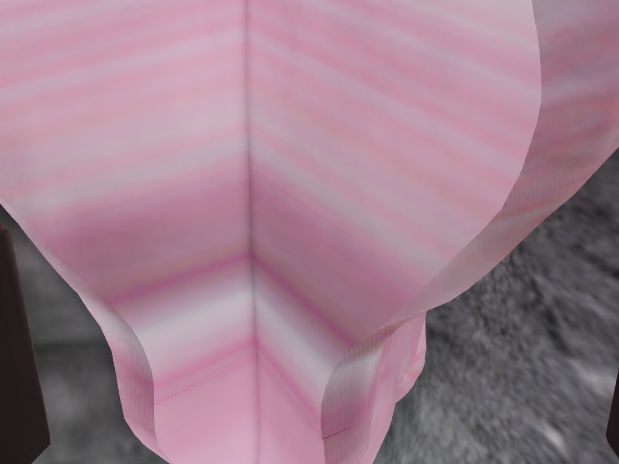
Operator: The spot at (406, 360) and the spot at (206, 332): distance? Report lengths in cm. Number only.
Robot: 5
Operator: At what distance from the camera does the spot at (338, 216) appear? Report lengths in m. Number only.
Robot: 0.07
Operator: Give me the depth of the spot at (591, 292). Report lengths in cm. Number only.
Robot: 13
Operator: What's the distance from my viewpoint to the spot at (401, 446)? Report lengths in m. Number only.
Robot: 0.16
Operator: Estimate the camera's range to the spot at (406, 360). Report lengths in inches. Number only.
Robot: 5
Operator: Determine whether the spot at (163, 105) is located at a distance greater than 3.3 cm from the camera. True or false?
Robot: True
